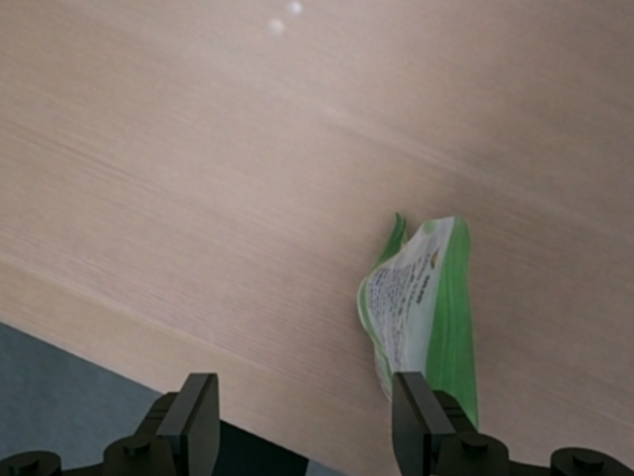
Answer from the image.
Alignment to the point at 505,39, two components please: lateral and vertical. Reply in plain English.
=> The gripper is lined up with the point at 505,39 once it moves 10.6 centimetres right and 12.7 centimetres up.
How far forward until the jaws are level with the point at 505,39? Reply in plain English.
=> Looking down the gripper's axis, the fingertips are behind the point at 505,39 by 17.7 centimetres.
